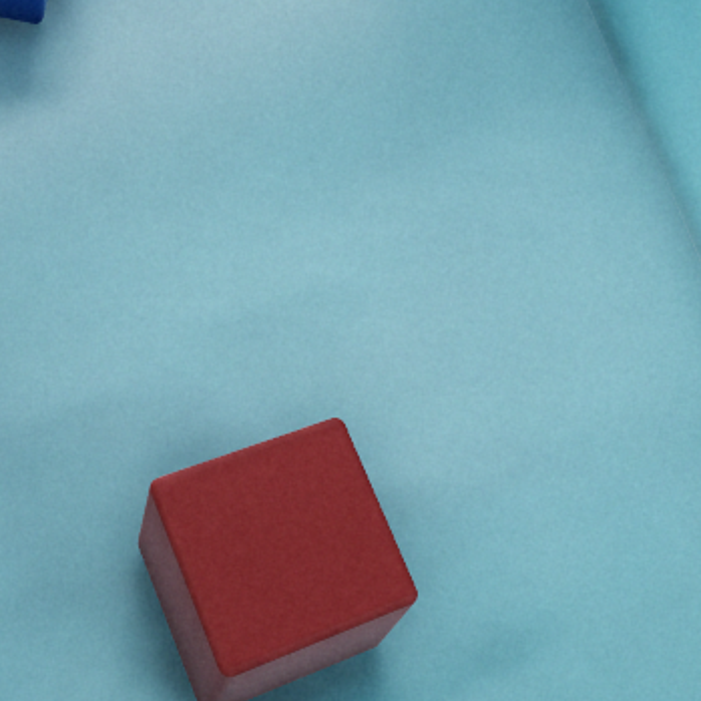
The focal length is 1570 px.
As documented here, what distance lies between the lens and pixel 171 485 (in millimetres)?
254

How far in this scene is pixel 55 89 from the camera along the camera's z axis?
317mm

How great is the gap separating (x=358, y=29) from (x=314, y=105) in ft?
0.07

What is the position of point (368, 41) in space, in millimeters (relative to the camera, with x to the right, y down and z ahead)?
(4, -67, 336)

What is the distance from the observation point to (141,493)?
28.8 centimetres

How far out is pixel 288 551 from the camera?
0.831ft

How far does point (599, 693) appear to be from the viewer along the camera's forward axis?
0.947 feet

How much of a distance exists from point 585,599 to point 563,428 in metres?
0.03

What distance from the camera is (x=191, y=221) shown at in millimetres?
311

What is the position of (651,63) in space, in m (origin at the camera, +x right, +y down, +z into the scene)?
(0.065, -0.063, 0.334)

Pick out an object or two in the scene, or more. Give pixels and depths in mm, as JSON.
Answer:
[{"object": "red cube", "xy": [282, 519], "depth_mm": 255}]

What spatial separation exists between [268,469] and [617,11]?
0.15 meters

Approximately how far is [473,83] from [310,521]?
4.80 inches

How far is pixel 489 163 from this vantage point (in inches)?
12.97

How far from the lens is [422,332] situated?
311mm
